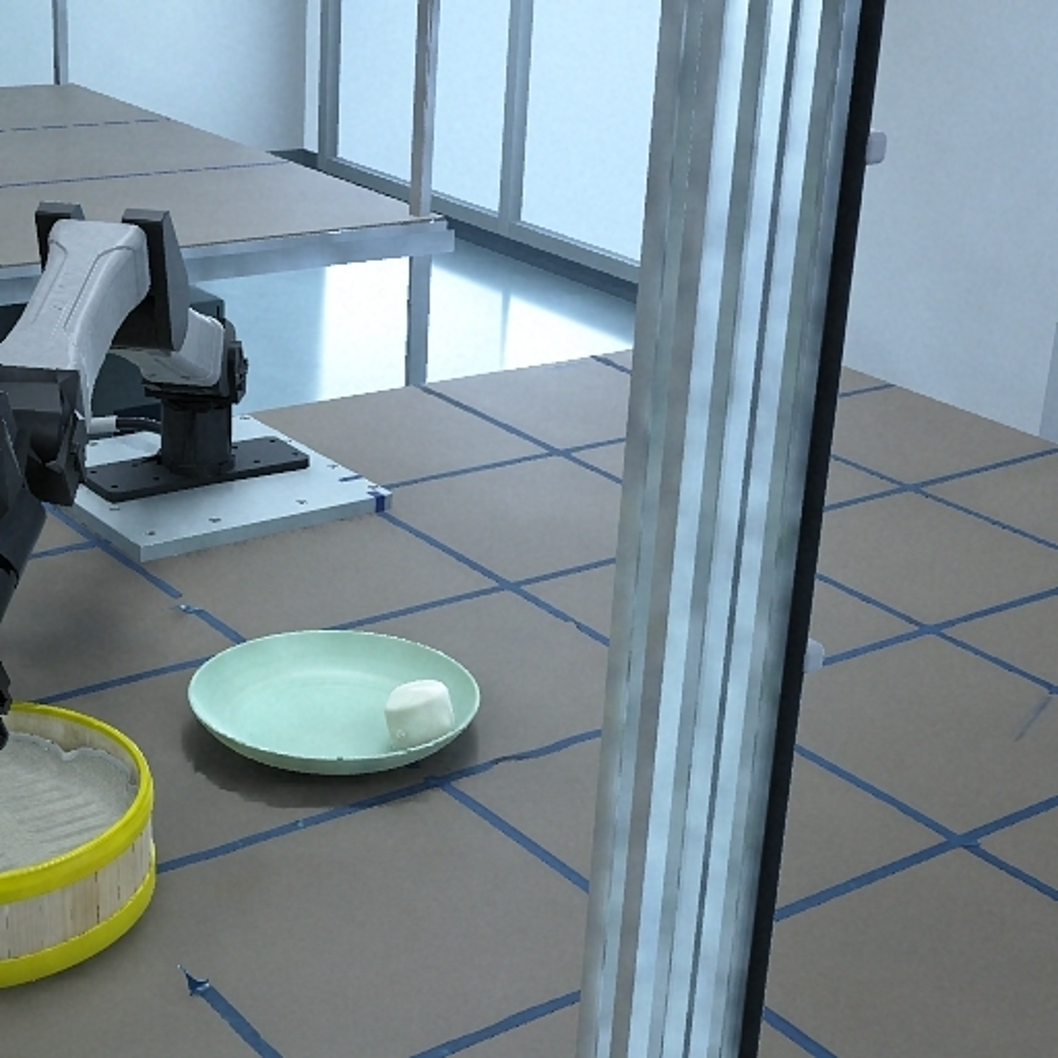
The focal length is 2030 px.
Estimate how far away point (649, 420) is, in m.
0.681
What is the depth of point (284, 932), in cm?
116.0
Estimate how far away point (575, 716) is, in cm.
143.9
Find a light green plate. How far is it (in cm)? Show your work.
Pixel: (282, 724)
Edges: (190, 702), (478, 702)
Size in the image = 478 - 190 = 288 px
Physical size ≈ 19.6 cm
Distance = focal length · physical size / size in the image = 2030 · 19.6 / 288 = 138.2 cm
